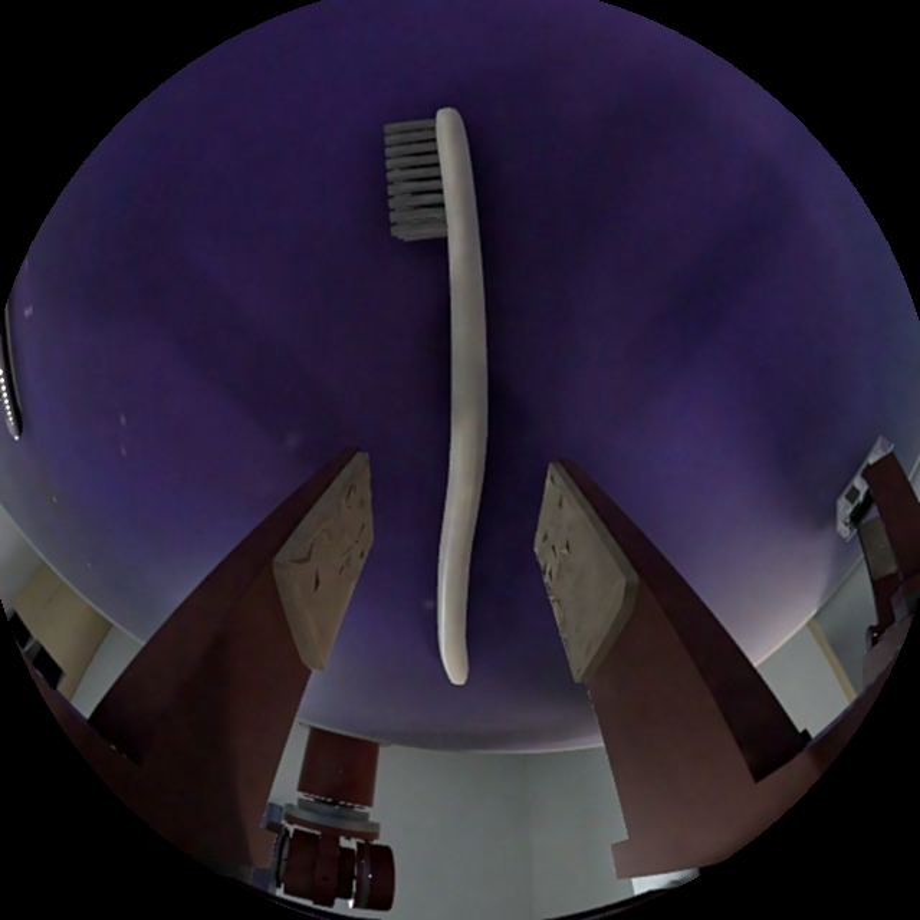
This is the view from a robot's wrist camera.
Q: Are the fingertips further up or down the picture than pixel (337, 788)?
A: up
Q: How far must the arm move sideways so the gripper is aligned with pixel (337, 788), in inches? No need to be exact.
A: left 6 inches
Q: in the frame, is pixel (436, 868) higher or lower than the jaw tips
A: lower
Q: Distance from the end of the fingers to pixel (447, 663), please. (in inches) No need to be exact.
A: 3 inches
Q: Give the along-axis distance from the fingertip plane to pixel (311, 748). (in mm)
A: 64 millimeters
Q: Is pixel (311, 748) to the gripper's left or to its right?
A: left
